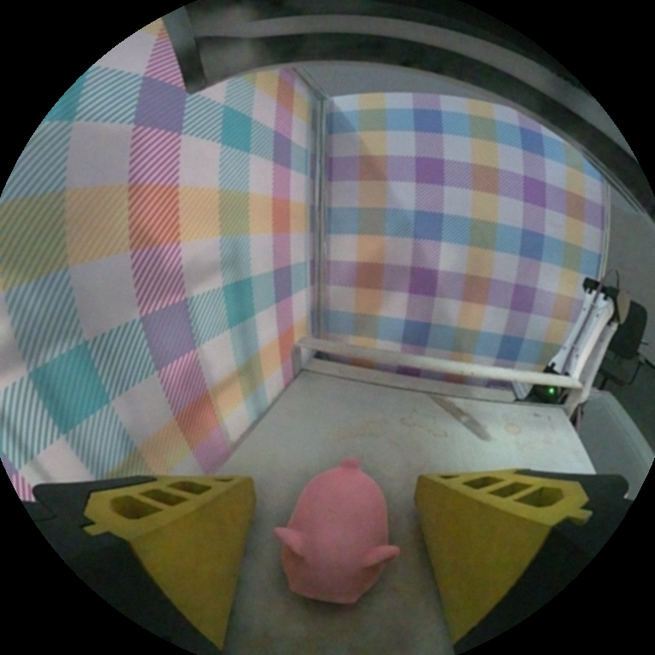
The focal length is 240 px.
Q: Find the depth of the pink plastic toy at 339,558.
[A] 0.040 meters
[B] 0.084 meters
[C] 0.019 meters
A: [A] 0.040 meters
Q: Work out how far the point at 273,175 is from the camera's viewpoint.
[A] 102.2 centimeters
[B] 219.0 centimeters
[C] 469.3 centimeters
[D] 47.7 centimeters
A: [D] 47.7 centimeters
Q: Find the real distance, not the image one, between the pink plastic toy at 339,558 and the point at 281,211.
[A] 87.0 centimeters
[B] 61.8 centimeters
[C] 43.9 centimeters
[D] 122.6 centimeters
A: [B] 61.8 centimeters
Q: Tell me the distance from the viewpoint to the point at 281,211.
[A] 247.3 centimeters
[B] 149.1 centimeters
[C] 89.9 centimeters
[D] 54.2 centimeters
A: [D] 54.2 centimeters
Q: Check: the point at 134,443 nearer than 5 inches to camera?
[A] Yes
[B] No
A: [B] No
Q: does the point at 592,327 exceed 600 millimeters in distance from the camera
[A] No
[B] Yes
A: [A] No
